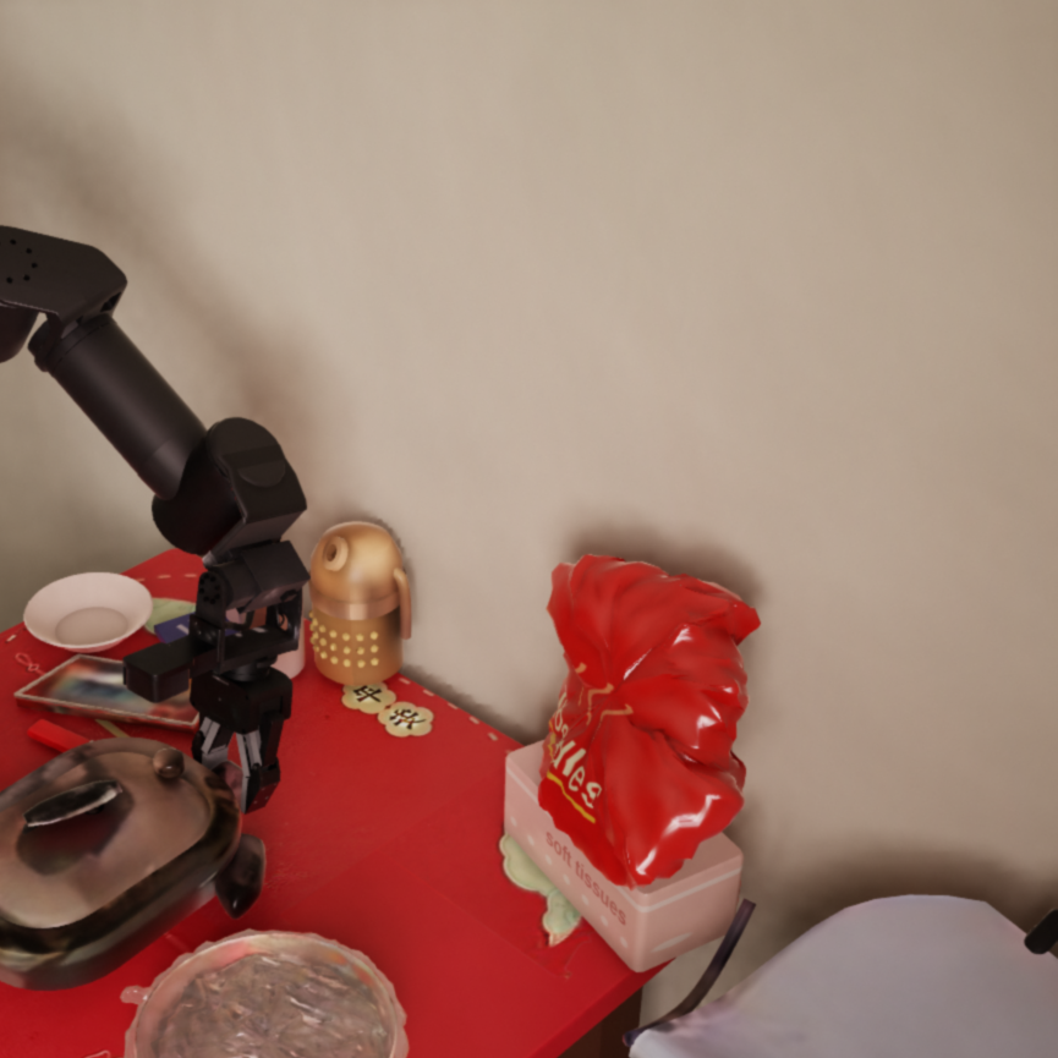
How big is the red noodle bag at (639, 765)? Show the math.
Physical size ≈ 26.8 cm
Edges: (629, 887), (657, 566)
Size in pixels = √((657 - 629)² + (887 - 566)²) = 322 px
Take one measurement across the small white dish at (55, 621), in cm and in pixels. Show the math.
Physical size ≈ 13.9 cm
Edges: (24, 612), (151, 612)
Size in pixels = 151 - 24 = 127 px
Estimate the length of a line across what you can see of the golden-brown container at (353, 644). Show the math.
Physical size ≈ 9.5 cm
Edges: (313, 644), (403, 644)
Size in pixels = 403 - 313 = 90 px
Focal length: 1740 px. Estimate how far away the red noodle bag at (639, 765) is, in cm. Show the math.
Depth = focal length · physical size / size in pixels = 1740 · 26.8 / 322 = 144.8 cm
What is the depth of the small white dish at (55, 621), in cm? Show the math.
Depth = focal length · physical size / size in pixels = 1740 · 13.9 / 127 = 190.4 cm
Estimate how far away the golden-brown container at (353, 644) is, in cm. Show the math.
Depth = focal length · physical size / size in pixels = 1740 · 9.5 / 90 = 183.7 cm
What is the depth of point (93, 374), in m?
1.532
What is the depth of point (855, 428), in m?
1.335
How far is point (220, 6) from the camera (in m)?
1.624
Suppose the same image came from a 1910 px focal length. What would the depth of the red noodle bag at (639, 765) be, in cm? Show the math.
Depth = focal length · physical size / size in pixels = 1910 · 26.8 / 322 = 159.0 cm
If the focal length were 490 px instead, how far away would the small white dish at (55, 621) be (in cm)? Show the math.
Depth = focal length · physical size / size in pixels = 490 · 13.9 / 127 = 53.6 cm
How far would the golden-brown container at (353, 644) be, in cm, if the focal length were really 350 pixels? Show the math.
Depth = focal length · physical size / size in pixels = 350 · 9.5 / 90 = 36.9 cm
